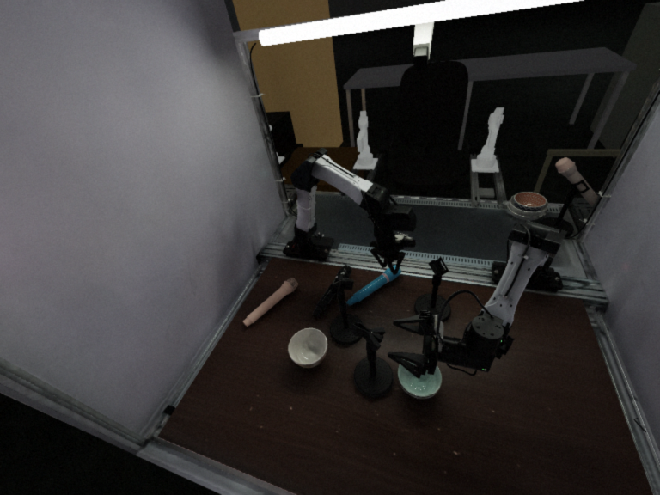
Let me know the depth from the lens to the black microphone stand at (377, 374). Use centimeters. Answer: 80.8 centimetres
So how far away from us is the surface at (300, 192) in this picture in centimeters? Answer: 98.4 centimetres
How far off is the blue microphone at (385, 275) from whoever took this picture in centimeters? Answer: 104.6 centimetres
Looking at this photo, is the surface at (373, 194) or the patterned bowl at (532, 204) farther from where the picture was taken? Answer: the patterned bowl at (532, 204)
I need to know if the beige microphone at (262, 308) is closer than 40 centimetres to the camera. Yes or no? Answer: no
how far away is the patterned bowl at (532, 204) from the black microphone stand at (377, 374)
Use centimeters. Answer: 98.7 centimetres
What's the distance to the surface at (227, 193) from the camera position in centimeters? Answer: 104.8 centimetres
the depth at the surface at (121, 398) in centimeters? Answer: 75.2 centimetres
